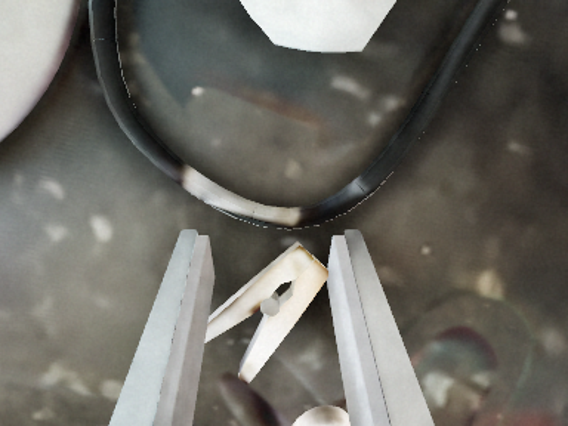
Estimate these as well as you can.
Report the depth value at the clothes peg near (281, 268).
3.9 in
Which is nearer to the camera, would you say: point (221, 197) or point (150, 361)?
point (150, 361)
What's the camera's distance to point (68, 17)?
4.0 in
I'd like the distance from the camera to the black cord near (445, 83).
4.2 in
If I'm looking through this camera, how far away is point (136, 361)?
2.5 in
